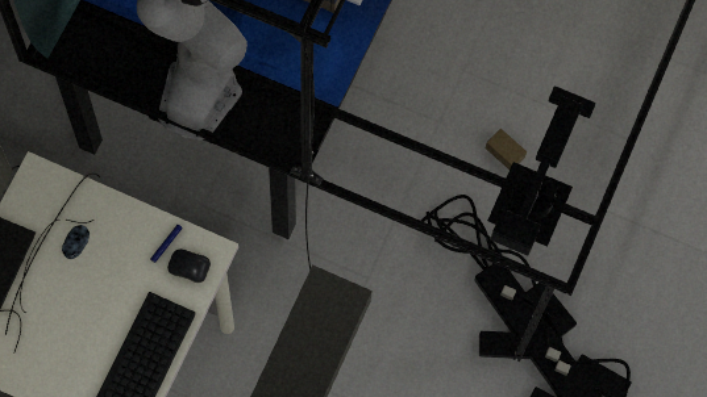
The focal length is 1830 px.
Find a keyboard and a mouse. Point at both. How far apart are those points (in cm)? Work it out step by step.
Keyboard: pixel (128, 391), depth ≈ 414.0 cm
Mouse: pixel (188, 270), depth ≈ 422.9 cm
Offset across the image ≈ 29.6 cm
Depth offset = 422.9 − 414.0 = 8.9 cm
Straight-line distance = √(offset across the image² + depth offset²) = √(29.6² + 8.9²) = 30.9 cm
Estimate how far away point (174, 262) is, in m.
4.25
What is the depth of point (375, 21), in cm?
447.0
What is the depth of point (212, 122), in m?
4.36
